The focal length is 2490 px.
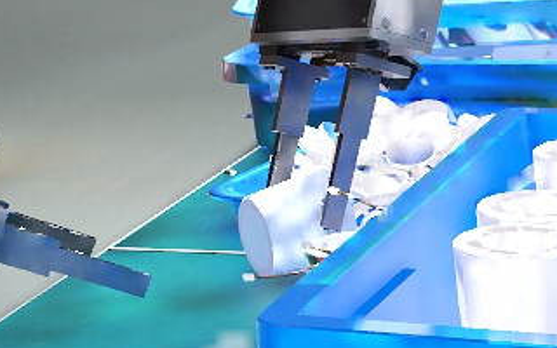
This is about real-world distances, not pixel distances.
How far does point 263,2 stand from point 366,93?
12.9 centimetres

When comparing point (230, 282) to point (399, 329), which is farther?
point (230, 282)

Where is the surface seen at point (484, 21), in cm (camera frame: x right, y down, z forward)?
(14.3, -10.6, 173.2)

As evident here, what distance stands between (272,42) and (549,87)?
0.273 meters

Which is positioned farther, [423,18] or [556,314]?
[423,18]

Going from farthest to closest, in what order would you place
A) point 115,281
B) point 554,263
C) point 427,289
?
point 115,281
point 427,289
point 554,263

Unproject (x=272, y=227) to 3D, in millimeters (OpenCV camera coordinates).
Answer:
(-4, 31, 1452)

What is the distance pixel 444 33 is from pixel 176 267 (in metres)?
0.325

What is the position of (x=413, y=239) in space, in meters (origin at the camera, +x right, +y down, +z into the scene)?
(0.062, 0.030, 1.150)

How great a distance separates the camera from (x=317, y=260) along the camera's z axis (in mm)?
1313

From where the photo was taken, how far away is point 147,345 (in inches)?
53.46

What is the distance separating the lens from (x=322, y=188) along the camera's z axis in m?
1.468

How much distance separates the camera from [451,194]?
1.214 m

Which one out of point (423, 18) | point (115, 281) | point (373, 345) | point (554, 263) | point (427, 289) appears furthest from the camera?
point (423, 18)

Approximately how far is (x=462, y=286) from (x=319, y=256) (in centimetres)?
21.1

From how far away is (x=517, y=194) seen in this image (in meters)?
1.199

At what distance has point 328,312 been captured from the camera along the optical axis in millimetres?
1033

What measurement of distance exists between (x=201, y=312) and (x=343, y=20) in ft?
0.621

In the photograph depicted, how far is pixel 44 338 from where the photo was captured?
1.382 metres

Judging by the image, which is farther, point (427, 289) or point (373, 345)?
point (427, 289)

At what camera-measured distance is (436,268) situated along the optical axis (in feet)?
3.858

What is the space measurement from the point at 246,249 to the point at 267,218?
0.045 meters

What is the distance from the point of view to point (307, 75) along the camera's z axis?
1.528 metres
